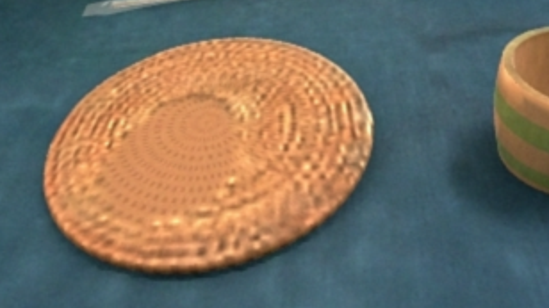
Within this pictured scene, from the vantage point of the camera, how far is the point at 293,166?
0.692ft

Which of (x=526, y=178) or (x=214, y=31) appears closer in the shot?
(x=526, y=178)

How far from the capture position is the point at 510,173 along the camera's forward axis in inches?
8.07

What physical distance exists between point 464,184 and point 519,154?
24 mm

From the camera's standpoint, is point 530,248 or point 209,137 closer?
point 530,248

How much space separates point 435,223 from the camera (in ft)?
0.629

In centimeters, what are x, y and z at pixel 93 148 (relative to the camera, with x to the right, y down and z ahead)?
(-8.6, -0.3, 23.2)

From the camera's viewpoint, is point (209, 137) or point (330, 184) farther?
point (209, 137)

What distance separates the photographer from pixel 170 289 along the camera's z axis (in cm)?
18.3

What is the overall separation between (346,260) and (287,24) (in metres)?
0.175

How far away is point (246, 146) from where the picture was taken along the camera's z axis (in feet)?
0.729

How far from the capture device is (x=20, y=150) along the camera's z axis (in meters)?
0.247

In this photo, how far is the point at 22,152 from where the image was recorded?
0.246 m

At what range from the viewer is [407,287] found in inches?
6.88

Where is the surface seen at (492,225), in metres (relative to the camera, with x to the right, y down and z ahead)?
(0.081, 0.026, 0.189)

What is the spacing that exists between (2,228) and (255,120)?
0.120 m

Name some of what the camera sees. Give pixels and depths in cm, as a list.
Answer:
- woven round coaster [252, 175]: 21.0 cm

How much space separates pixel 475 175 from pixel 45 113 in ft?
0.720
